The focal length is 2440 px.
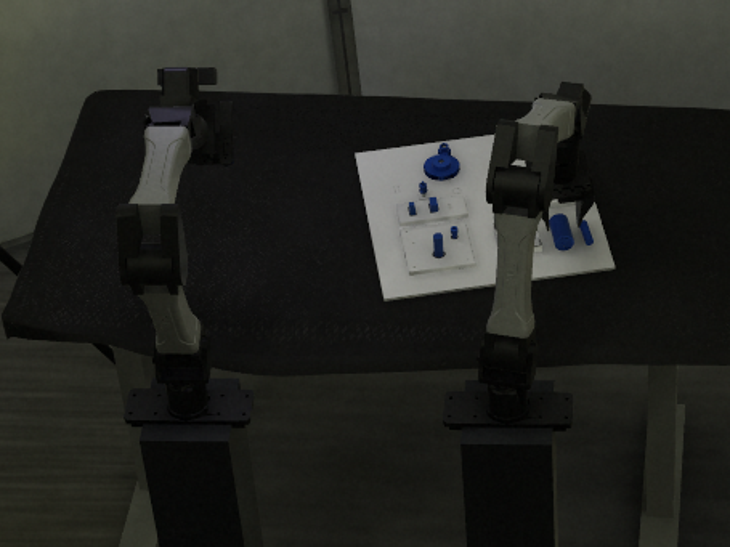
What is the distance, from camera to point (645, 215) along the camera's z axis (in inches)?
161.38

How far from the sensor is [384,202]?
4162 millimetres

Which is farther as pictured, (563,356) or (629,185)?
(629,185)

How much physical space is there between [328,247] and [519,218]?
1.855 ft

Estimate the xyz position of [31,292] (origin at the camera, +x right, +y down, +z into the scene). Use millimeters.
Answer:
(-555, 32, 4062)

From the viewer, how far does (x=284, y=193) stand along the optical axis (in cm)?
420.9

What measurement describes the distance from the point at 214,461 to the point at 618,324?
2.239 ft

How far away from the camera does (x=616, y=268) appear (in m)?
4.01

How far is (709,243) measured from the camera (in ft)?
13.24

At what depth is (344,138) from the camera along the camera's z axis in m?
4.31

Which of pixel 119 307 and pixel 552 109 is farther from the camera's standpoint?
pixel 119 307

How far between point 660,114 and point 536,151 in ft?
2.48

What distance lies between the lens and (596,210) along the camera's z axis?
4.11 meters

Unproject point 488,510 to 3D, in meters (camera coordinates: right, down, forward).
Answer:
(0.194, 0.373, 3.833)

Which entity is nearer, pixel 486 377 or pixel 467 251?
pixel 486 377

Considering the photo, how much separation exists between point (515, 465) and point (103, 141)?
3.469 feet

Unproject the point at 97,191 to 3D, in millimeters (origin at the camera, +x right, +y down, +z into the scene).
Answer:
(-466, -142, 4247)

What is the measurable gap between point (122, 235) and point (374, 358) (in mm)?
585

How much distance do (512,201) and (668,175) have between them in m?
0.65

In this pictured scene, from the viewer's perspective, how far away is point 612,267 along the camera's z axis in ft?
13.13

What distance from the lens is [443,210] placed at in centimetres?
412.2
